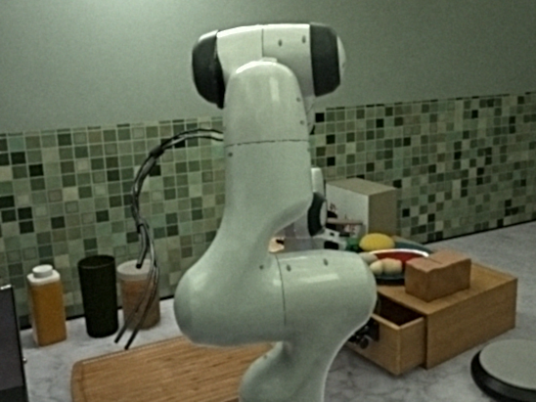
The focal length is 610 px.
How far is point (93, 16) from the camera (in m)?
1.433
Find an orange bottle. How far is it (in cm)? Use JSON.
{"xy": [46, 292], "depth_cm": 137.8}
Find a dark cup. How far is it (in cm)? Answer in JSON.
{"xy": [95, 283], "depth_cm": 139.9}
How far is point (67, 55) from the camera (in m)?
1.421
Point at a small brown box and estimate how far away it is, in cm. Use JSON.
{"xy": [434, 278], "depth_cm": 129.1}
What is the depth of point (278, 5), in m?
1.644
